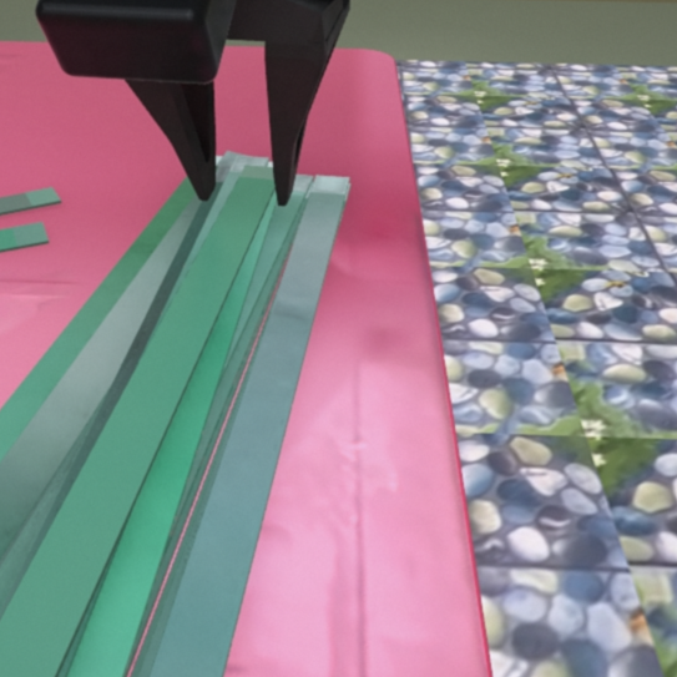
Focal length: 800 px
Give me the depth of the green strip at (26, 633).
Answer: approximately 18.1 centimetres
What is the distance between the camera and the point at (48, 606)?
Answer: approximately 18.7 centimetres
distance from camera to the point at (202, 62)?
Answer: approximately 19.7 centimetres
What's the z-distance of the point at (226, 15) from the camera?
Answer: approximately 20.6 centimetres
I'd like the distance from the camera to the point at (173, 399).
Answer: approximately 24.7 centimetres
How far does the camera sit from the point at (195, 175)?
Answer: approximately 31.8 centimetres
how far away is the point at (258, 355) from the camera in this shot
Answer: approximately 27.6 centimetres
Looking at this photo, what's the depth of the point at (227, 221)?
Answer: approximately 33.9 centimetres
